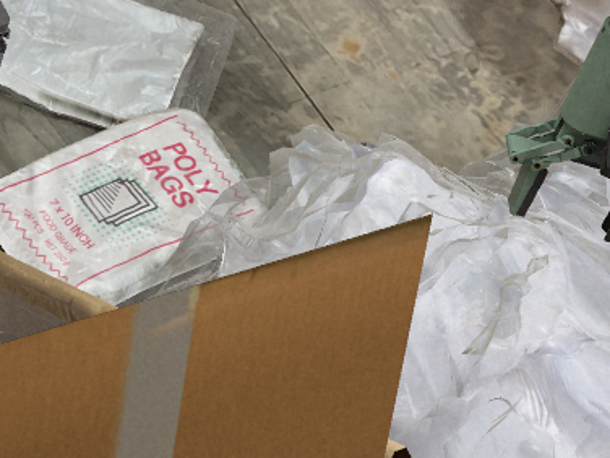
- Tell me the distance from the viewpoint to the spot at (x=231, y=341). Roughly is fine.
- about 2.4 metres
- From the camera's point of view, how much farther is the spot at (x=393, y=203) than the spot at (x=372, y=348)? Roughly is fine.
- about 0.8 metres
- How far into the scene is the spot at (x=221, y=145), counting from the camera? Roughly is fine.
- about 3.6 metres
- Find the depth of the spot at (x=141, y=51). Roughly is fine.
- about 3.7 metres
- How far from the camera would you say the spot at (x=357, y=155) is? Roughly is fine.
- about 3.3 metres
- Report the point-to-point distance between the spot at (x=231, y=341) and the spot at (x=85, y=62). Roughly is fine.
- about 1.2 metres
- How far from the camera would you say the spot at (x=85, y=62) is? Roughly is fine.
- about 3.6 metres
